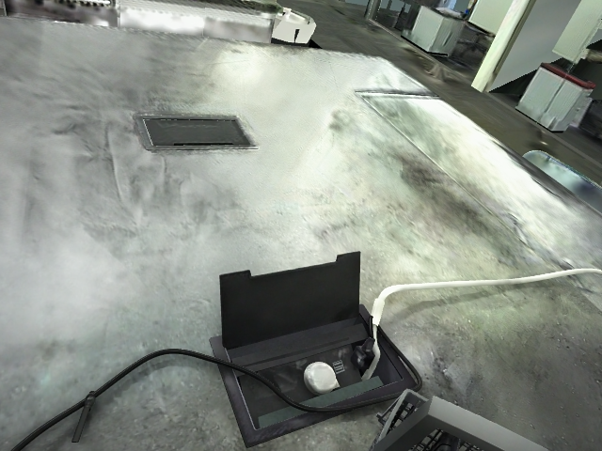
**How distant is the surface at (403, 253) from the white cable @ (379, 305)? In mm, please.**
178 millimetres

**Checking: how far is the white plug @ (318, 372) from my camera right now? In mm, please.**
518 millimetres

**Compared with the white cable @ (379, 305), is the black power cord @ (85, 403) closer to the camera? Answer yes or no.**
Yes

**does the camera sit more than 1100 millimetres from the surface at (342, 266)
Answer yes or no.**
No

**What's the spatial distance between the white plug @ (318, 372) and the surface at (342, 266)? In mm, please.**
141 millimetres

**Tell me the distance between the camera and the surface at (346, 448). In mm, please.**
456 millimetres

